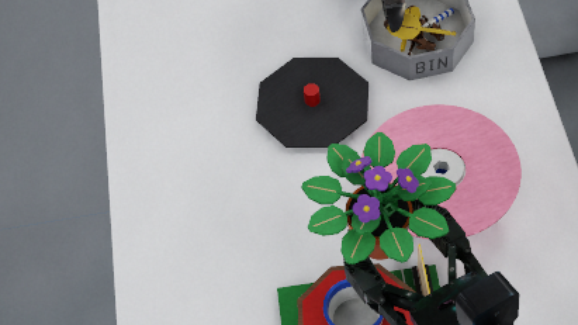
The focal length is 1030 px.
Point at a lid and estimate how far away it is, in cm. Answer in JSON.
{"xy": [324, 111], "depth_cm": 137.4}
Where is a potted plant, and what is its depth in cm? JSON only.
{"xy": [380, 232], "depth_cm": 102.0}
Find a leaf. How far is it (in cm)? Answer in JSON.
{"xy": [409, 21], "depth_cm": 138.8}
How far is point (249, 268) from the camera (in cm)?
126.7
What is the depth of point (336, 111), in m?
1.373
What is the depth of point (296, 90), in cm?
139.6
